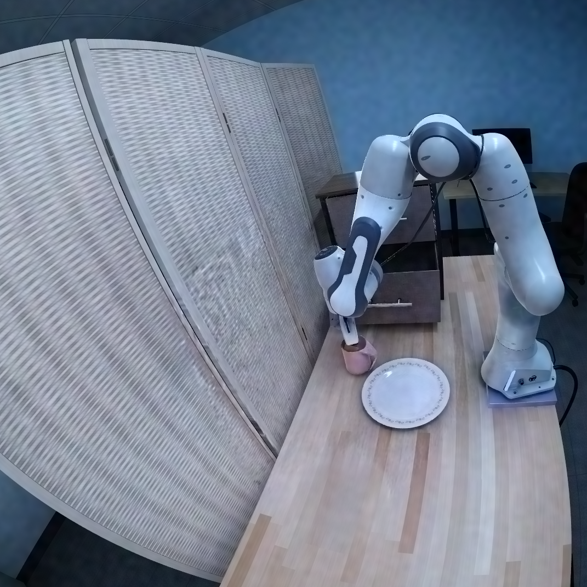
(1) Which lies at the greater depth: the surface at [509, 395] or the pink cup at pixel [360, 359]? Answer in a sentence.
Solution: It would be the pink cup at pixel [360, 359].
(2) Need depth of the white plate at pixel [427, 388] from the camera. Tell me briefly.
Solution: 78.8 centimetres, roughly.
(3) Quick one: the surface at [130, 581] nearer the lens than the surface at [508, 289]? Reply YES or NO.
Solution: NO
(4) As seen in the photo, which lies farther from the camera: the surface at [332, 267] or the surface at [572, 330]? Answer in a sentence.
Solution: My answer is the surface at [572, 330].
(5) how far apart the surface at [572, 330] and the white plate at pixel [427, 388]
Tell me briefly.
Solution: ~175.4 centimetres
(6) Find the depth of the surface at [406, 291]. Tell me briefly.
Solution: Approximately 92.3 centimetres.
